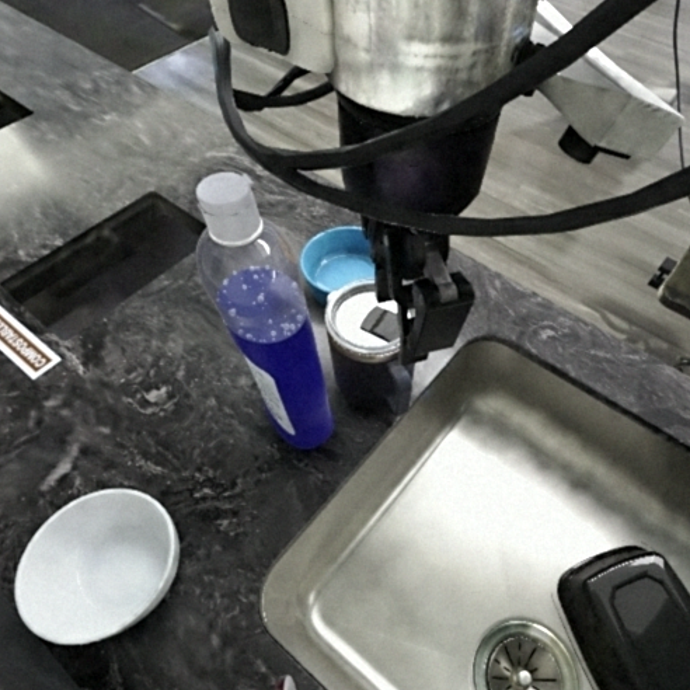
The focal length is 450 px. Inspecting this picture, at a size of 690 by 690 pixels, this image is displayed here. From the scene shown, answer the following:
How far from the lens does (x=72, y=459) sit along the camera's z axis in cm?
46.9

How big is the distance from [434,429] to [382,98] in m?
0.474

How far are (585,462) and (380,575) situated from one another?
1.021ft

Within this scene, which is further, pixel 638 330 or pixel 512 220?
pixel 638 330

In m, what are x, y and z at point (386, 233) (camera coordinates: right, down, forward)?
(0.026, -0.059, 0.263)

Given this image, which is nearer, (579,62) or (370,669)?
(579,62)

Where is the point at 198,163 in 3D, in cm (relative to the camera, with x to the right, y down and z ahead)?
(-21.4, -26.3, 75.3)

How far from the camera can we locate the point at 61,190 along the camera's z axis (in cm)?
72.9

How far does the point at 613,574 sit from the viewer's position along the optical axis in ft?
1.445

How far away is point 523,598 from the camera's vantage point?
0.477m

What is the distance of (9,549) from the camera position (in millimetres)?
419

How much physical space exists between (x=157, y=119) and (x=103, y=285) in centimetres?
29.0

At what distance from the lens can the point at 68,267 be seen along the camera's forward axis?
679 mm

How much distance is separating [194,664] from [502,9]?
0.455 metres

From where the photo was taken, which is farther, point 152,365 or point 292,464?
point 152,365

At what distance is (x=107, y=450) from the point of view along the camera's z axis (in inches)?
18.57

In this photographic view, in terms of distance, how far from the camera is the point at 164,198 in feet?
2.331
